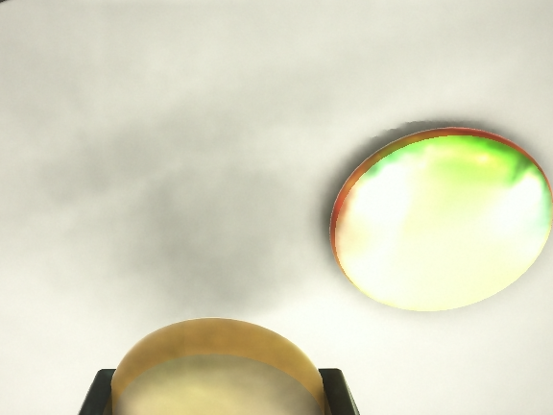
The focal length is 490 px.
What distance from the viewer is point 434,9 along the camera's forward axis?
0.15 metres

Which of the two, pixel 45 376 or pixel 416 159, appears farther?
pixel 45 376

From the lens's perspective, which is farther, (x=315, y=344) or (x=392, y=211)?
(x=315, y=344)

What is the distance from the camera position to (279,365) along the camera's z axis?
0.421ft

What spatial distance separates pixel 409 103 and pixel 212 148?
64 millimetres

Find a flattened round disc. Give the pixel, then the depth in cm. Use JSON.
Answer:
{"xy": [487, 218], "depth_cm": 16.8}

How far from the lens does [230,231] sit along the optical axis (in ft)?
0.58

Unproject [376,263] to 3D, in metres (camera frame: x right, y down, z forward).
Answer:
(0.035, 0.019, 0.174)

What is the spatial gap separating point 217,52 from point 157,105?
25 mm

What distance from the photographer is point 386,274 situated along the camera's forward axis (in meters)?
0.18

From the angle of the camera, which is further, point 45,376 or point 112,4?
point 45,376

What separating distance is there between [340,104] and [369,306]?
8.2 cm

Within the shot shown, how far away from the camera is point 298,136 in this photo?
161 mm

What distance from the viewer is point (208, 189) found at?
167mm

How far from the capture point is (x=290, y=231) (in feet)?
0.58

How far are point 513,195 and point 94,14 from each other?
141 mm

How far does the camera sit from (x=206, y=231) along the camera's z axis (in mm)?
175

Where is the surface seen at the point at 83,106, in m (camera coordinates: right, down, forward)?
(-0.061, -0.032, 0.152)
